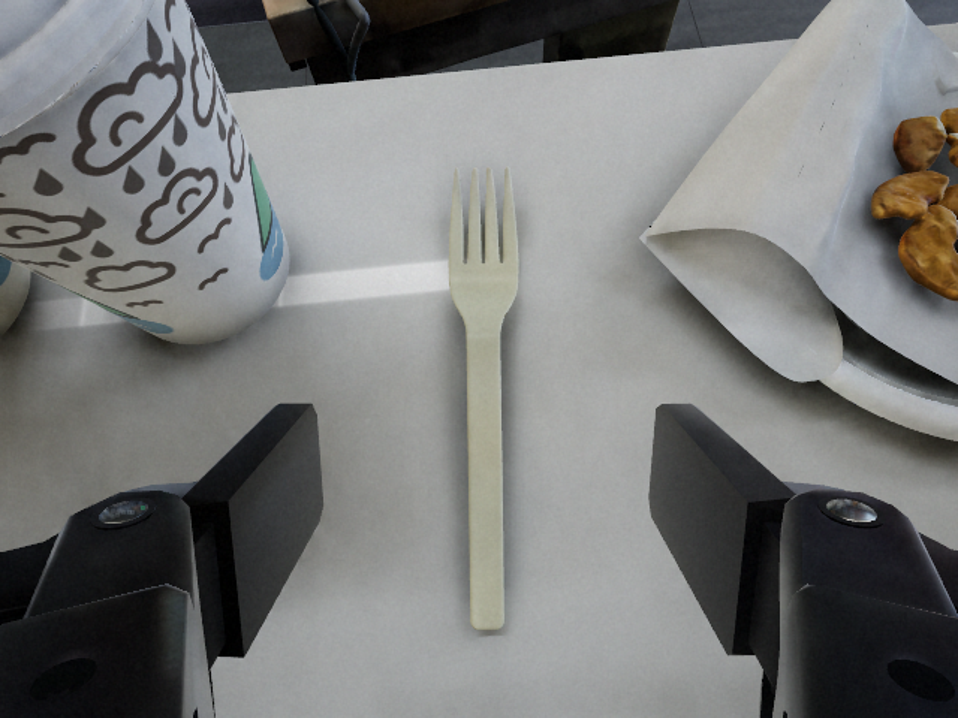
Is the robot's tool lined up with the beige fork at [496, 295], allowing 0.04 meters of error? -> Yes.
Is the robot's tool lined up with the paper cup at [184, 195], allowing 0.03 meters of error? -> No.
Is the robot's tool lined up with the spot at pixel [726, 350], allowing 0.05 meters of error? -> No.
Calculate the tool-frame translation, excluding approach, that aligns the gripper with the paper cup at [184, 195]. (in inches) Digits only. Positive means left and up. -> (2.8, 1.9)
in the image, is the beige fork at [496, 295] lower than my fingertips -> No.
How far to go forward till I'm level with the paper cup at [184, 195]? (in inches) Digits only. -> 1.7
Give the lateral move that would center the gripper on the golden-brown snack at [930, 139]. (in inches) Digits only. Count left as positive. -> -5.9
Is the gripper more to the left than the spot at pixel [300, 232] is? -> No.
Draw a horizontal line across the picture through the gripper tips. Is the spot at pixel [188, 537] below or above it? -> Below.
